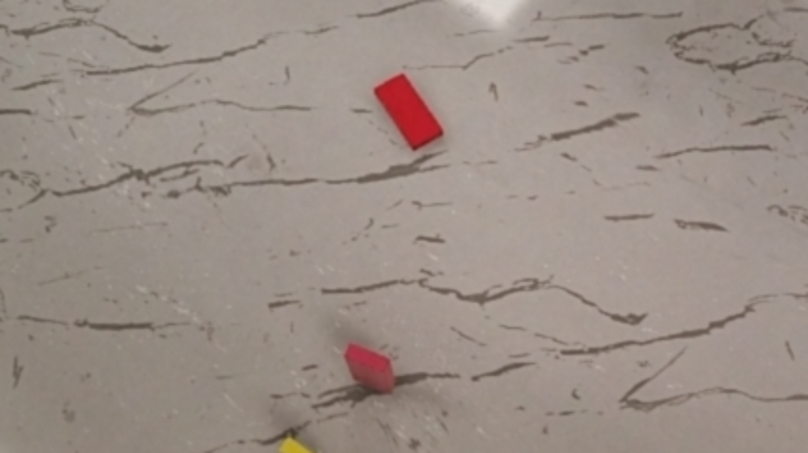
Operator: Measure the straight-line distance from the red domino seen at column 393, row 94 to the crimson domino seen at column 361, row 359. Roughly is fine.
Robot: 0.16 meters.
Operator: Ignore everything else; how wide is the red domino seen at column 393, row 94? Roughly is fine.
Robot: 0.02 meters.
